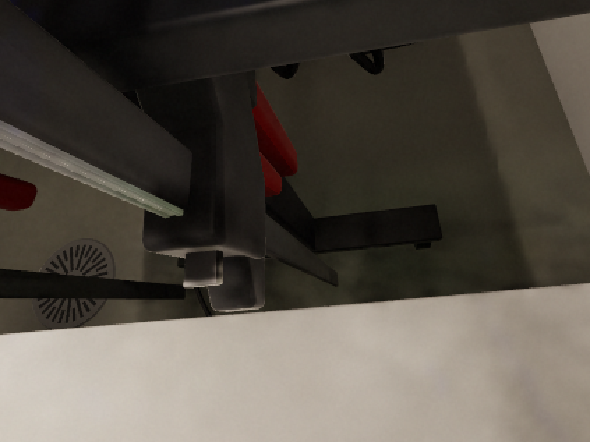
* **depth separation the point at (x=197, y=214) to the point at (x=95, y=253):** 0.825 meters.
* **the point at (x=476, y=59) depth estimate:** 0.783 meters.
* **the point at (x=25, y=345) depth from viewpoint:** 0.168 meters.
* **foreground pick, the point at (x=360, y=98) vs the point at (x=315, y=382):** The point at (x=315, y=382).
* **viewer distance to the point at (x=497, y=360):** 0.119 meters.
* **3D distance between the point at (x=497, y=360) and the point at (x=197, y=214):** 0.116 meters.
